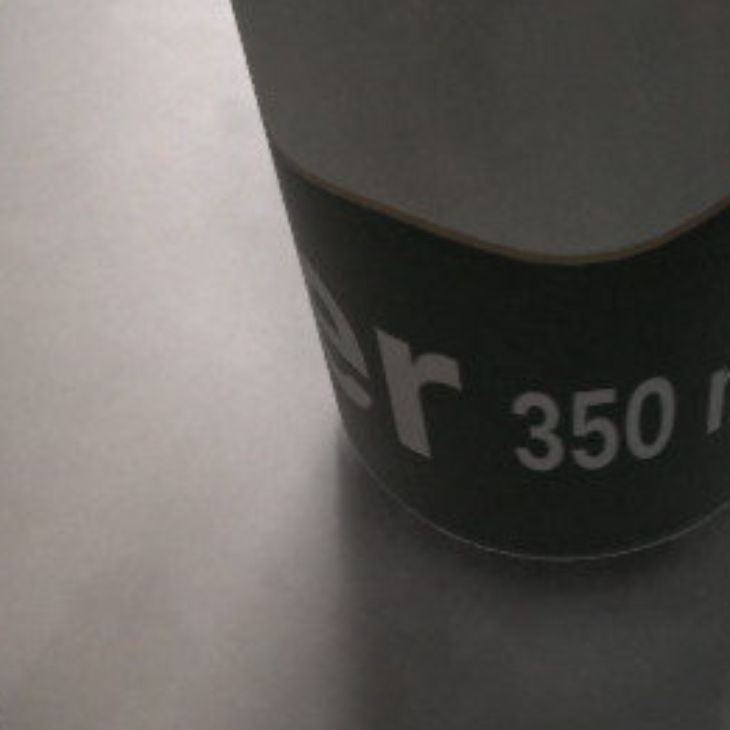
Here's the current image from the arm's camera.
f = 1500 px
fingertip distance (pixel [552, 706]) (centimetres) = 4.4
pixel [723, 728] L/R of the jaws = right
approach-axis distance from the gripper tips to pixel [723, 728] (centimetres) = 0.5
